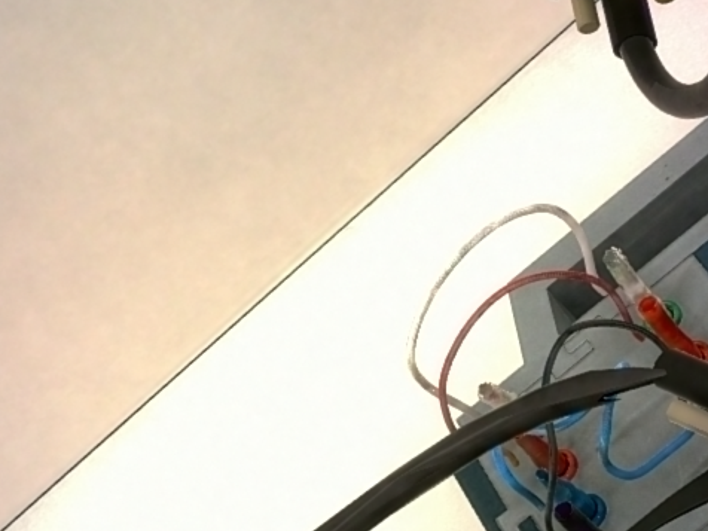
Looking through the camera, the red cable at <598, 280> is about 69.3 cm away.
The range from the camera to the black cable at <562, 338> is 65.7 cm.
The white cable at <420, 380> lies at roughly 70.4 cm from the camera.
